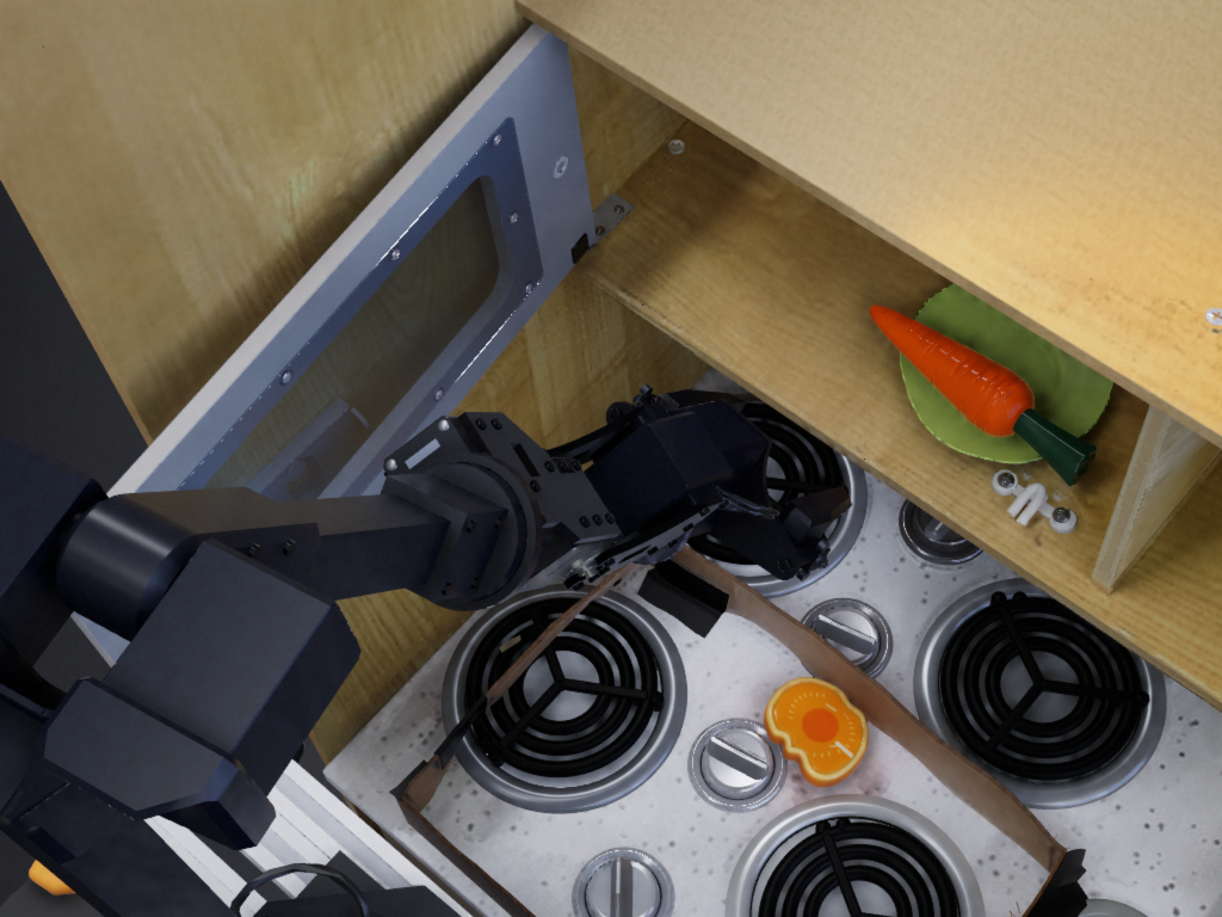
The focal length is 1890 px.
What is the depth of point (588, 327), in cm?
100.5
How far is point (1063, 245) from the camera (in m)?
0.695
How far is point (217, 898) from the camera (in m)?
0.507
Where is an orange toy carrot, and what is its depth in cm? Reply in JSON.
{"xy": [979, 394], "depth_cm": 83.1}
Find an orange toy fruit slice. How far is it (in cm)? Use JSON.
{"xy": [833, 731], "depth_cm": 103.1}
